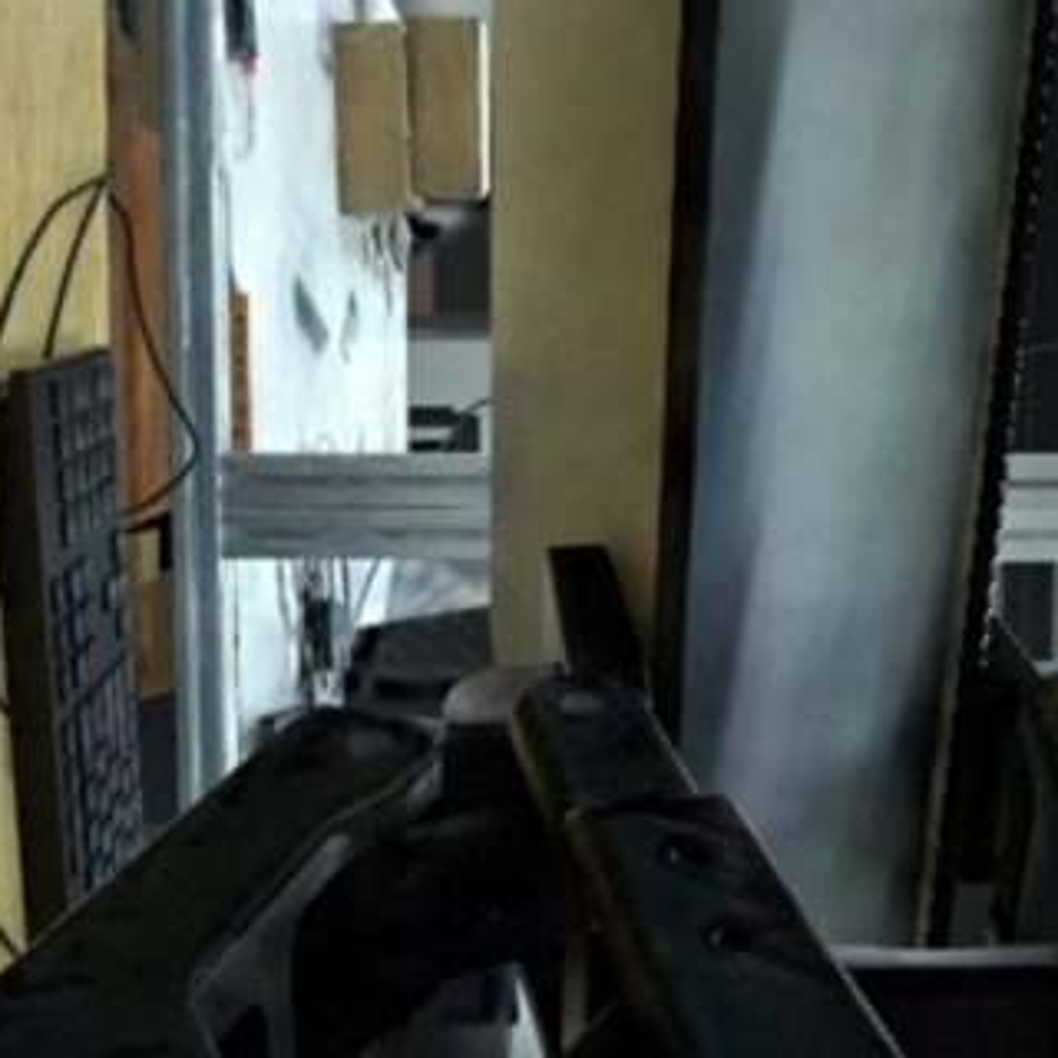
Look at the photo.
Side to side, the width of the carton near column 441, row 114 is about 9cm.
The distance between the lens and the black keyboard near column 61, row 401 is 63cm.
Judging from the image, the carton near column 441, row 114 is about 18cm long.
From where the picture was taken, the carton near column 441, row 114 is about 156cm away.
